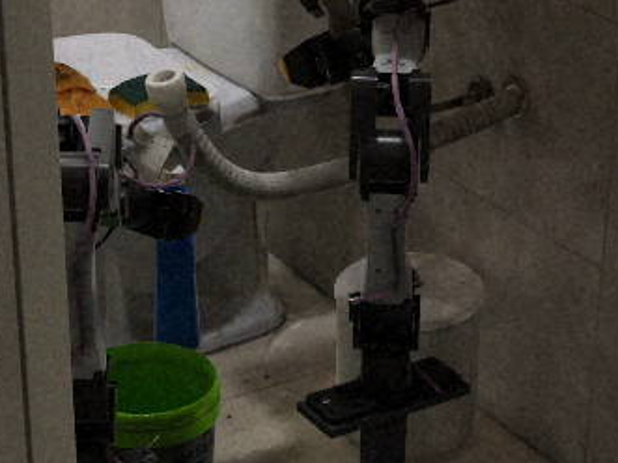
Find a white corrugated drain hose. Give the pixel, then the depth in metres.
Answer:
(305,180), 2.513 metres

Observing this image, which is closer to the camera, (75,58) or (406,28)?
(406,28)

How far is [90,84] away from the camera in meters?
2.741

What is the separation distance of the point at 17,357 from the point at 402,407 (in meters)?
1.093

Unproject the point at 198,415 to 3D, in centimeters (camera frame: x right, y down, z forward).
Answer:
(-13.9, 23.2, 247.0)

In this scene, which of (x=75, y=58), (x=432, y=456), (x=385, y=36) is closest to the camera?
(x=385, y=36)

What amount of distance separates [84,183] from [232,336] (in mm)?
938

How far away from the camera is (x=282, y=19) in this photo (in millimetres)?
2744

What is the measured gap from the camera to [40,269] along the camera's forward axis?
136.3 centimetres

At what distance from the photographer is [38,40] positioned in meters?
1.295

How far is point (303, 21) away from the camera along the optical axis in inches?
108.75

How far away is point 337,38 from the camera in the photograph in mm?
2517

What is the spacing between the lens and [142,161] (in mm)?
2503

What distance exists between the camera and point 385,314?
2.392 meters

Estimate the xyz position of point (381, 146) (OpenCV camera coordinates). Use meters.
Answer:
(0.082, -0.096, 2.207)

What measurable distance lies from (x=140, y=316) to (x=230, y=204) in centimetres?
21.5

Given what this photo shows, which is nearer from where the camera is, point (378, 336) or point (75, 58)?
point (378, 336)

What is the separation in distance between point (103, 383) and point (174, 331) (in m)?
0.462
